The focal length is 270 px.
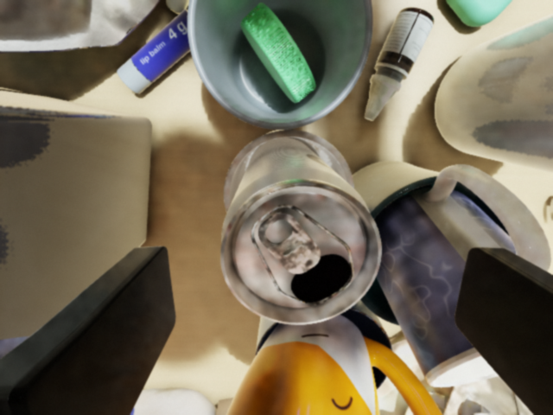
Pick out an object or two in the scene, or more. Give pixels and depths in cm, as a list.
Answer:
- dropper bottle [399,41]: 18.7 cm
- blue lip balm [137,66]: 19.4 cm
- green lid [287,65]: 15.6 cm
- silver drink can [281,204]: 8.9 cm

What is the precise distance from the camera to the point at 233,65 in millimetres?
205

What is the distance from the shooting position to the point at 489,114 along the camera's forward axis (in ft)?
0.517

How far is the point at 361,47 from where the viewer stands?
0.441 ft

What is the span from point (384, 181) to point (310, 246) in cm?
11.3

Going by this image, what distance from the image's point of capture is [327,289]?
0.100 metres

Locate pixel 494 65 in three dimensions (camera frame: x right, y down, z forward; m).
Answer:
(0.125, -0.081, 0.156)

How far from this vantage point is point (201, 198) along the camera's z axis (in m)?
0.247

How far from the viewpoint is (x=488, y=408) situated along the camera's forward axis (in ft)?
0.728

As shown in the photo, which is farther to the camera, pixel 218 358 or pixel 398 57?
pixel 218 358

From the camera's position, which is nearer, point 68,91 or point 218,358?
point 68,91

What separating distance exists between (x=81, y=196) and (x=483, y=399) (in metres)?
0.330

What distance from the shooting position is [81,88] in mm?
218

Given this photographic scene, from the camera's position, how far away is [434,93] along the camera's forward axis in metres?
0.220

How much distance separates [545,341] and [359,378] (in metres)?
0.125

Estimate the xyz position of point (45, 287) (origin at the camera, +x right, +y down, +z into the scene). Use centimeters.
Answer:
(-11.1, 3.9, 13.1)

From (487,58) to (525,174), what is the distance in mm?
133

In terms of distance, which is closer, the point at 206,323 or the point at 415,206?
the point at 415,206
